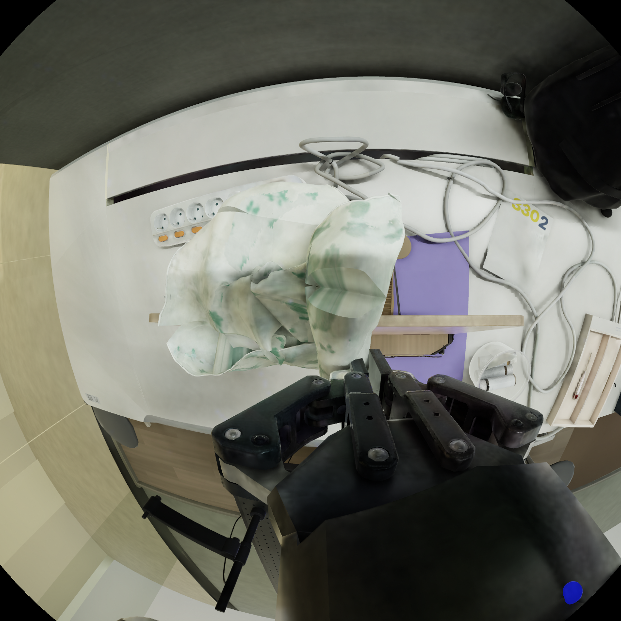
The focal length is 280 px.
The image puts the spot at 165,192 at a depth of 0.485 m.
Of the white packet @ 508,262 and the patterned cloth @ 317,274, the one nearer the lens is the patterned cloth.
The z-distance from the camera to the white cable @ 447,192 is 0.404 m.
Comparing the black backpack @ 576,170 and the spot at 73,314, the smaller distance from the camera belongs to the black backpack @ 576,170.
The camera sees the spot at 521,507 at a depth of 0.026 m.
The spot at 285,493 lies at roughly 0.061 m from the camera.
